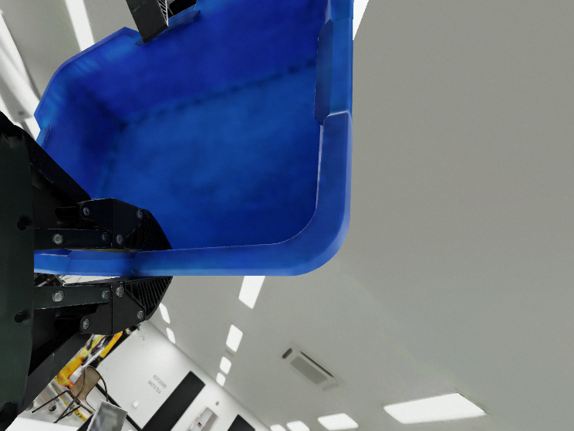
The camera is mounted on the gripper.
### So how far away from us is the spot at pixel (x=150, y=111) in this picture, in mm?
314

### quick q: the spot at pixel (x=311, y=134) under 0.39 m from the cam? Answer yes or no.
yes

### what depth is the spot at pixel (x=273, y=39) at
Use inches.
9.7

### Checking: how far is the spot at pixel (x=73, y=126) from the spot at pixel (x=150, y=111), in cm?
8.9

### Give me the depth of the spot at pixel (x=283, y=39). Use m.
0.247

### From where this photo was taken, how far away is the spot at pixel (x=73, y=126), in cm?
28.1

